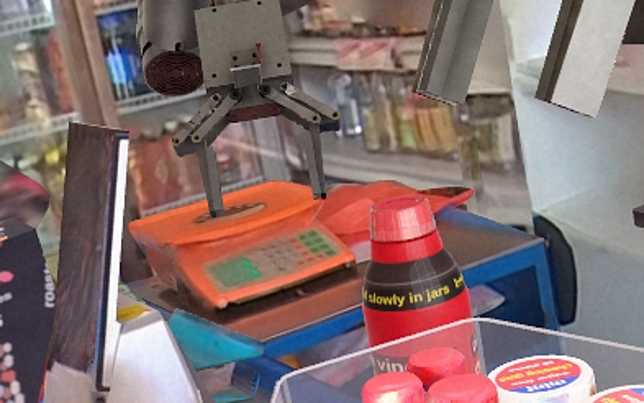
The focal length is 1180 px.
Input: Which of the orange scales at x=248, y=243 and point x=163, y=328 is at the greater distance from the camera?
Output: orange scales at x=248, y=243
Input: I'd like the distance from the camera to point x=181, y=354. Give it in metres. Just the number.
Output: 1.20
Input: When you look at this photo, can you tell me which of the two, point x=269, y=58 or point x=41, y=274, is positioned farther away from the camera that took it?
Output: point x=41, y=274
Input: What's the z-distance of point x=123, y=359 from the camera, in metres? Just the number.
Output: 1.17
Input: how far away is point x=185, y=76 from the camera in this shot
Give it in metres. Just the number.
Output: 1.35
